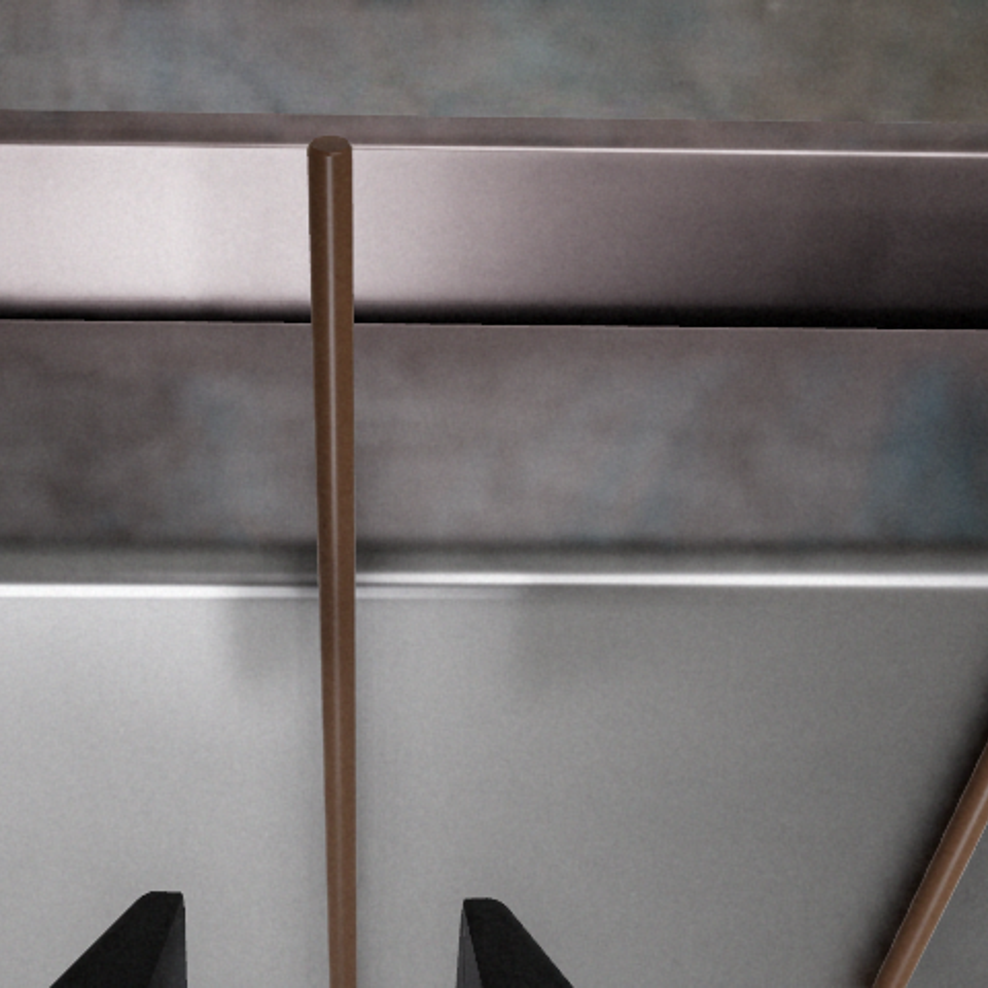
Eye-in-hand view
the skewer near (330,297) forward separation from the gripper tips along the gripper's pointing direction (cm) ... 0.7
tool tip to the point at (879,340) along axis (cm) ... 5.1
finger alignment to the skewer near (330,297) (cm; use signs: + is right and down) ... +0.1, -5.1
